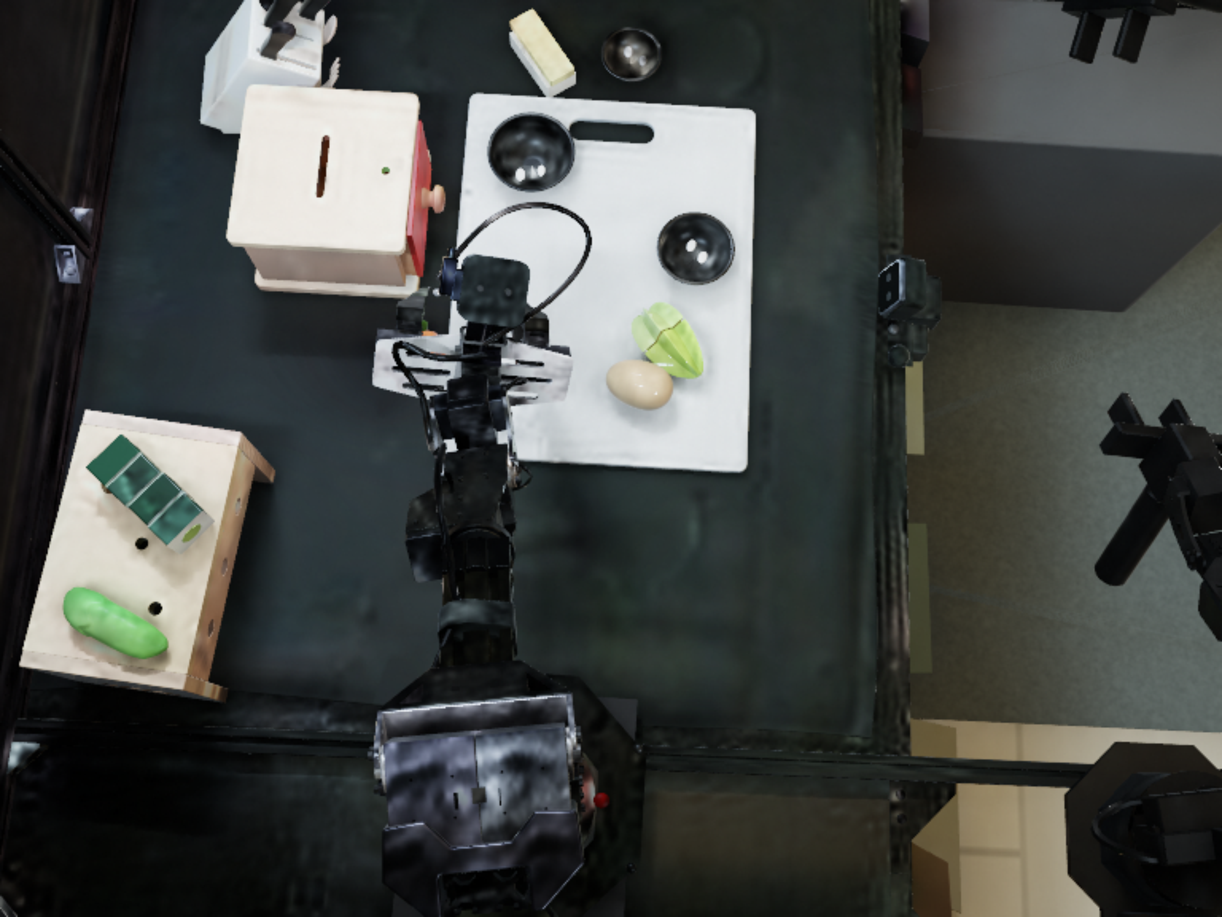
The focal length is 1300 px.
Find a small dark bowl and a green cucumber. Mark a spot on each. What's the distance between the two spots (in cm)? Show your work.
Small dark bowl: at (634, 48), depth ≈ 127.0 cm
Green cucumber: at (80, 605), depth ≈ 97.2 cm
Difference across the image ≈ 65.9 cm
Depth difference = 127.0 − 97.2 = 29.8 cm
Total distance = √(difference across the image² + depth difference²) = √(65.9² + 29.8²) = 72.3 cm
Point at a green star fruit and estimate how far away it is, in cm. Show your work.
Location: (662, 339)
Edges: (641, 313), (701, 373)
Size in pixels = √((701 − 641)² + (373 − 313)²) = 85 px
Physical size ≈ 7.6 cm
Distance from the camera = focal length × physical size / size in pixels = 1300 × 7.6 / 85 = 116.2 cm
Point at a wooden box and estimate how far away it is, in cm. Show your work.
Location: (311, 167)
Edges: (233, 185), (445, 198)
Size in pixels = √((445 − 233)² + (198 − 185)²) = 212 px
Physical size ≈ 18.0 cm
Distance from the camera = focal length × physical size / size in pixels = 1300 × 18.0 / 212 = 110.4 cm
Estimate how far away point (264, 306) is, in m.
1.196
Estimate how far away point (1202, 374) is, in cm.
200.8
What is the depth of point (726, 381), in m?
1.180
